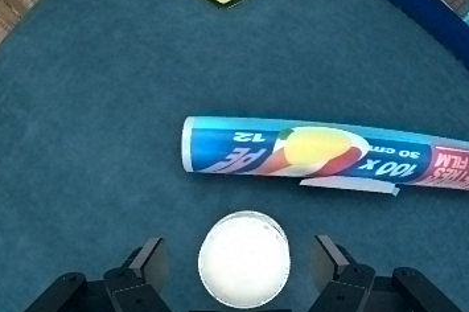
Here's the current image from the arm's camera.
> Would the white paper cup at pixel (254, 247) make it through a 4 cm-wide passage? True or false?
false
> Give the depth of the white paper cup at pixel (254, 247) relative to the camera. (in cm)
about 17.3 cm
